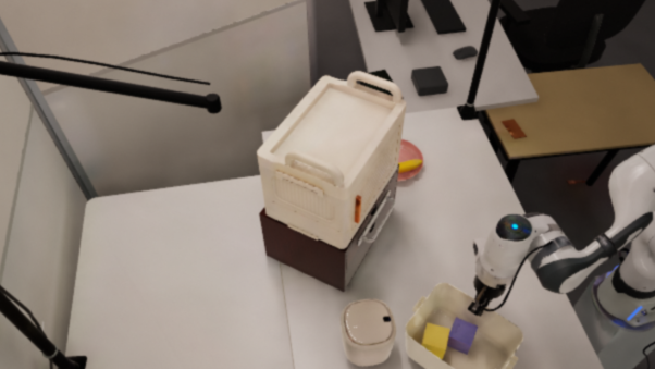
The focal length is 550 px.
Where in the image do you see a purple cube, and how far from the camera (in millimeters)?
[459,327], 1424 millimeters

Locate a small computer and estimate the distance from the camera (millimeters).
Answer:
[423, 87], 2154 millimeters

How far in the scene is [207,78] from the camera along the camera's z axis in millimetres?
2025

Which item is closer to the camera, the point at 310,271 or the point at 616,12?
the point at 310,271

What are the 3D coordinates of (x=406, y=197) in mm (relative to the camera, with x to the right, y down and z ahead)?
(260, 43, 1813)

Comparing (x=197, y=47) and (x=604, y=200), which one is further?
(x=604, y=200)

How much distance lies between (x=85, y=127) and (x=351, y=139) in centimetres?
101.5

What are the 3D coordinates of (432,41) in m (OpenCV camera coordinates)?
(0.462, -0.627, 2.423)

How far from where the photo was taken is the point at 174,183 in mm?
2282

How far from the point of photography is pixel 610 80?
228.1cm

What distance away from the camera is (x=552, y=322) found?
4.990 ft

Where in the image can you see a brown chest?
[296, 250]

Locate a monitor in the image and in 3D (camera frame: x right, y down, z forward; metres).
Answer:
(386, 11), at (0.276, -0.806, 2.565)

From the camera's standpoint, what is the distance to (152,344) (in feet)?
4.900

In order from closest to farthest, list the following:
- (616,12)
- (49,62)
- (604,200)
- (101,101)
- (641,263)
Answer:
1. (641,263)
2. (49,62)
3. (101,101)
4. (616,12)
5. (604,200)

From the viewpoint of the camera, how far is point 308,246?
1.502 m

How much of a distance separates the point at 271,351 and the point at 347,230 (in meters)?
0.401

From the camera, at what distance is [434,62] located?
2329mm

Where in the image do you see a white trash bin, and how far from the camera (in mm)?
[370, 316], 1387 mm

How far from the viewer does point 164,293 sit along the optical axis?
1.594 meters

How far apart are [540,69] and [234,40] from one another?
158.4 centimetres

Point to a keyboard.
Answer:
[434,9]

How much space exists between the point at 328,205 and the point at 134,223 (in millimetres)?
756
